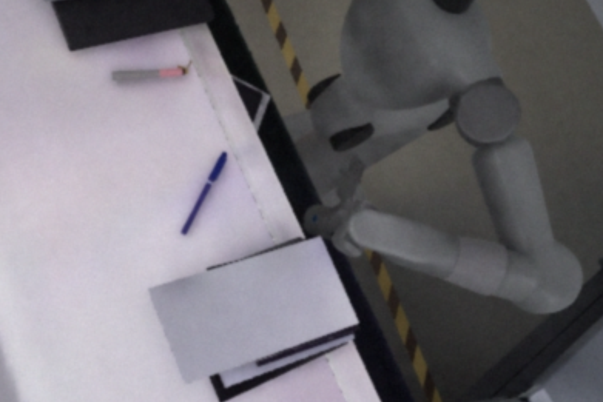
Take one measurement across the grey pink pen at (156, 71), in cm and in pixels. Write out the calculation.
Actual size ≈ 12.0 cm
Endpoints: (111, 78), (187, 67)
Apparent size = √((187 - 111)² + (78 - 67)²) = 77 px
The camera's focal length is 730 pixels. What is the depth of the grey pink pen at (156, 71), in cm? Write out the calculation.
Distance from the camera = focal length · actual size / apparent size = 730 · 12.0 / 77 = 113.8 cm
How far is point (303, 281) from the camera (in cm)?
99.8
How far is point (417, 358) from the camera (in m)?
2.499
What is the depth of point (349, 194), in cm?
132.6
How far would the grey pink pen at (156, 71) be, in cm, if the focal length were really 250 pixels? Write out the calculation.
Distance from the camera = focal length · actual size / apparent size = 250 · 12.0 / 77 = 39.0 cm
